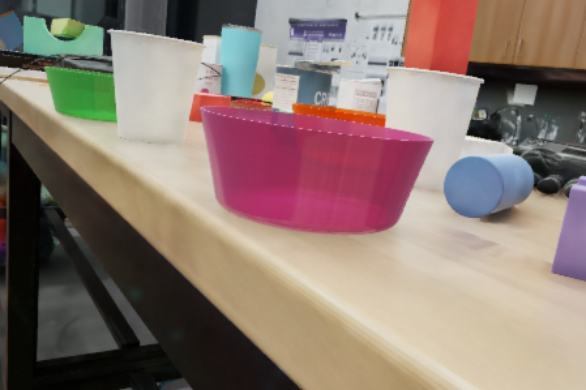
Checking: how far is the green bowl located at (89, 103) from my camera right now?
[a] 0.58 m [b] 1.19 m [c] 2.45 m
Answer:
a
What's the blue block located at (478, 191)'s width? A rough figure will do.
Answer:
0.04 m
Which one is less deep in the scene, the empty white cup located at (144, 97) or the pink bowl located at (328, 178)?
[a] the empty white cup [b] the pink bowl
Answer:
b
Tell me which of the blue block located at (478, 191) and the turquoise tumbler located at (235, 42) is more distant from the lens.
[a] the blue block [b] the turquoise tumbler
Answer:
b
